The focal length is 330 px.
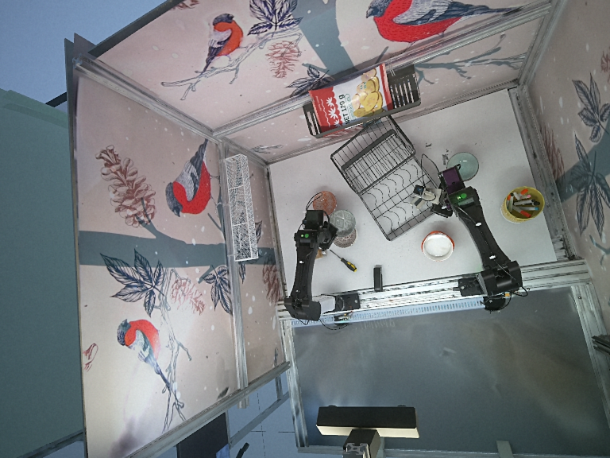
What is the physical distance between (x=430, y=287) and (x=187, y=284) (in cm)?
94.6

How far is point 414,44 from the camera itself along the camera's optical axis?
106.2 cm

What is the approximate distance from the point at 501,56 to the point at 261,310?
4.500 ft

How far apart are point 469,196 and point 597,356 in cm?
78.0

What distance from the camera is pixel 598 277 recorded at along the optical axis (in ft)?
3.593

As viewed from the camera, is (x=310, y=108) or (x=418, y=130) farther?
(x=418, y=130)

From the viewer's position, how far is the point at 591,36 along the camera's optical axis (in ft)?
2.619

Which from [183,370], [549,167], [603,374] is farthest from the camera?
[549,167]

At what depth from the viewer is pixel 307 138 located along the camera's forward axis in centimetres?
159.0

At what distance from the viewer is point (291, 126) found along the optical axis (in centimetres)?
146.0

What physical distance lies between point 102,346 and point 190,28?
838mm

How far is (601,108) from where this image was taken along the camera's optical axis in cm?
81.7

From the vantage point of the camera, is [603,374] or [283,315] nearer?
[603,374]

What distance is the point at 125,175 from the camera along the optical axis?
960 mm

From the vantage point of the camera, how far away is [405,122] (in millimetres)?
1456

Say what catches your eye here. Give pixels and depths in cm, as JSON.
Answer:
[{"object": "red chips bag", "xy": [361, 100], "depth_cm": 111.1}, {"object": "black wall shelf basket", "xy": [395, 75], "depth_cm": 110.1}, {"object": "black dish rack", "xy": [382, 139], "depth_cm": 145.4}, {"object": "white bowl", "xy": [434, 252], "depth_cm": 130.9}]

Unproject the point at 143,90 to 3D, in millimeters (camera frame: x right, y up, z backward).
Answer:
(-509, 437, -1031)

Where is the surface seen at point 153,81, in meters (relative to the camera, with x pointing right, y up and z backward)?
(-0.470, 0.458, -1.017)
